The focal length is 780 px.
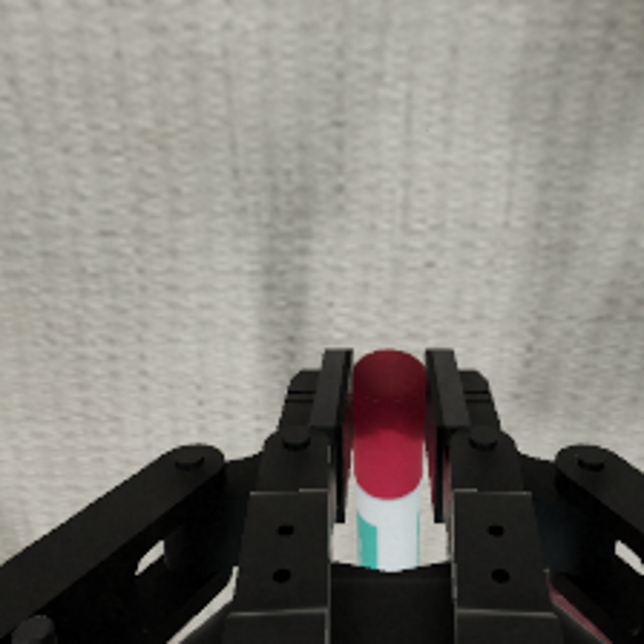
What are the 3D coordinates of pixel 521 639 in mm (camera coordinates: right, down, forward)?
(23, 36, 92)

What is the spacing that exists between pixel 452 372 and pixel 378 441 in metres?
0.026

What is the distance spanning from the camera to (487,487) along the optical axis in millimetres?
131

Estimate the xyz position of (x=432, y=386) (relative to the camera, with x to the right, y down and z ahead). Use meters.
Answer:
(0.024, 0.013, 0.164)

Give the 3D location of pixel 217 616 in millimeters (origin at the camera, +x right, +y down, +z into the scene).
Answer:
(-13, 39, 111)

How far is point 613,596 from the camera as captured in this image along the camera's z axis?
134 millimetres

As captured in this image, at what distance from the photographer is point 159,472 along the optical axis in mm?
139

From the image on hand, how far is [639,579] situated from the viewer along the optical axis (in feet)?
0.451

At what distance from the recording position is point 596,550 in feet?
0.445

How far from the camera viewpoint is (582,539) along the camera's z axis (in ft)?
0.444

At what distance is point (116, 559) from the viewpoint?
0.122m

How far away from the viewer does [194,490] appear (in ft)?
0.440

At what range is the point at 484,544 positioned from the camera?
0.111 m
